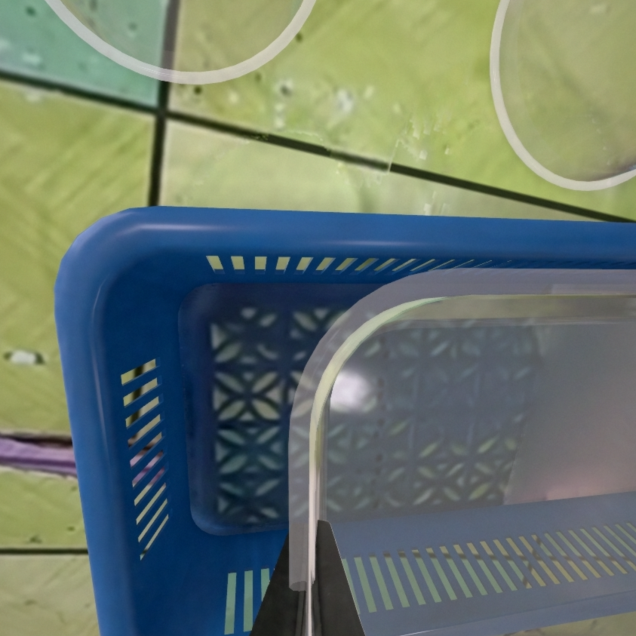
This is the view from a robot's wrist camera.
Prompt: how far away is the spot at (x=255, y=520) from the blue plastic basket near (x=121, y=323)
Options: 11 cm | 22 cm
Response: 11 cm

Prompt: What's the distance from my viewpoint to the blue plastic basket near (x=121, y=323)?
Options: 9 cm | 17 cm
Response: 9 cm

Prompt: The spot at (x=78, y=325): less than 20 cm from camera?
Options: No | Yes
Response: Yes

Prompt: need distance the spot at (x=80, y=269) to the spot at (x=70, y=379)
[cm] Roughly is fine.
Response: 3 cm

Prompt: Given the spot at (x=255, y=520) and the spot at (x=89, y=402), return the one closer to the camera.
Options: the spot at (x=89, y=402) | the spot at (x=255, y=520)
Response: the spot at (x=89, y=402)

